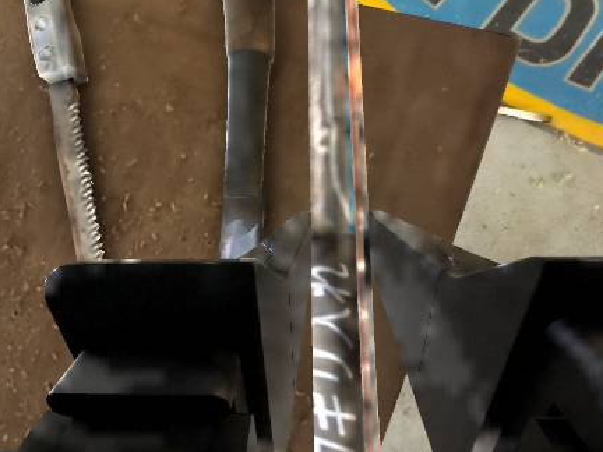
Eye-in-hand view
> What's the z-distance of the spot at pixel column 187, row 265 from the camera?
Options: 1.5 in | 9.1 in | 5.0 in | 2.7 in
1.5 in
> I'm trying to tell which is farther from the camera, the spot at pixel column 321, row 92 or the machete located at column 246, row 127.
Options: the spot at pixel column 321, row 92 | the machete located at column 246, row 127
the machete located at column 246, row 127
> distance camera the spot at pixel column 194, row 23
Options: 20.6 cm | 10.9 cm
20.6 cm
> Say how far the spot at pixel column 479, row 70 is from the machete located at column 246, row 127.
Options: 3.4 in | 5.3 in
5.3 in
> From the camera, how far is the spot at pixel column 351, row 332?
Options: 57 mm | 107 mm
107 mm
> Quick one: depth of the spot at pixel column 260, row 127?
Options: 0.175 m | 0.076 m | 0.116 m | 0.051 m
0.175 m
